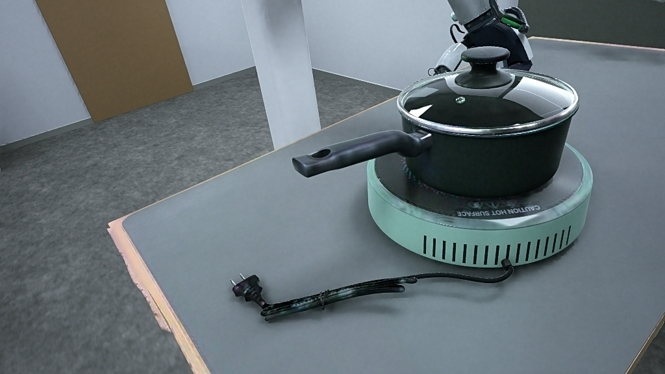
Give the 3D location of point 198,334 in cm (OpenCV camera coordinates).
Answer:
(-14.1, 15.5, 42.0)

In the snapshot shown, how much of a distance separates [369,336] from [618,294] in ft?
0.82

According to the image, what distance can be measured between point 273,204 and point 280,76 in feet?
2.10

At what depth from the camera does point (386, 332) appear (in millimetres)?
393

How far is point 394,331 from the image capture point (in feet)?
1.29

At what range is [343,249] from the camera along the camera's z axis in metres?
0.50

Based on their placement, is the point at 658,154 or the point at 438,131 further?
the point at 658,154

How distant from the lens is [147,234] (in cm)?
58.5

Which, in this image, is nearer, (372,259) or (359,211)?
(372,259)

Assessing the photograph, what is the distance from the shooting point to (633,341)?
0.35 meters

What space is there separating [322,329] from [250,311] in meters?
0.09

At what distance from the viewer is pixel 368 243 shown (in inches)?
20.00

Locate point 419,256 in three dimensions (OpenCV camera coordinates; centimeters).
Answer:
(10.4, 8.3, 47.6)

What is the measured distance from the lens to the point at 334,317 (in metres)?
0.42

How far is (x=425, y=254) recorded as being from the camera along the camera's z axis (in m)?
0.45

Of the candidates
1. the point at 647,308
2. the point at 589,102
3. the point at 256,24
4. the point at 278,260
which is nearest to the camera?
the point at 647,308

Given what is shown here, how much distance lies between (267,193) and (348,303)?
26.6 cm

